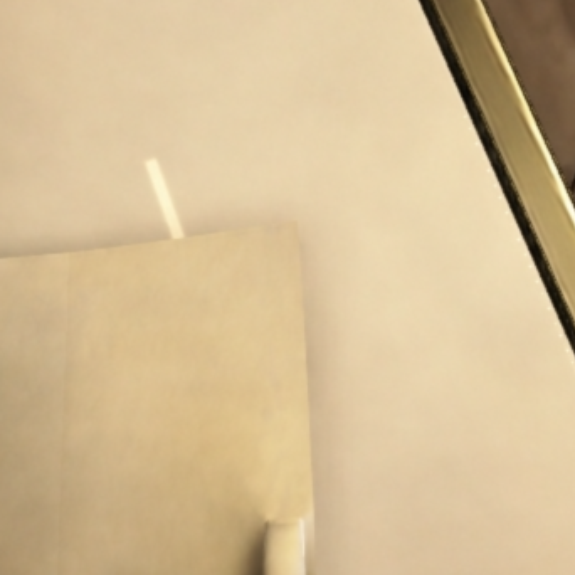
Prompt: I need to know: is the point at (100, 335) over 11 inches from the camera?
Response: nope

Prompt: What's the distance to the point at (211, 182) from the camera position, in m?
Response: About 0.192 meters.

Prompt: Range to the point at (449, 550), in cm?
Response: Estimated at 16.8 centimeters.

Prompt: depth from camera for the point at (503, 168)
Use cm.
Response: 23.8 centimeters.

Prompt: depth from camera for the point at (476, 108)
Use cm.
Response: Maybe 24.3 centimeters.

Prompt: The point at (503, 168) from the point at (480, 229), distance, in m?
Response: It's about 0.065 meters.

